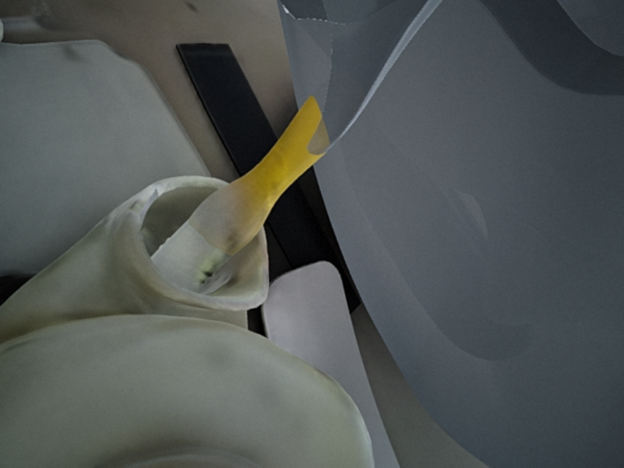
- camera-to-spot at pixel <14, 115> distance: 163 mm.
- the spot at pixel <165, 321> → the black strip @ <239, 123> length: 197 mm.
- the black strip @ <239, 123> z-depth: 250 mm.
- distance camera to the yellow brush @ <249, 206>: 147 mm.
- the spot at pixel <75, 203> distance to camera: 168 mm.
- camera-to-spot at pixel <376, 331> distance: 283 mm.
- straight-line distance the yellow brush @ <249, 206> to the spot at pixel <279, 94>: 177 mm.
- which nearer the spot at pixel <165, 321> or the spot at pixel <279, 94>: The spot at pixel <165, 321>.
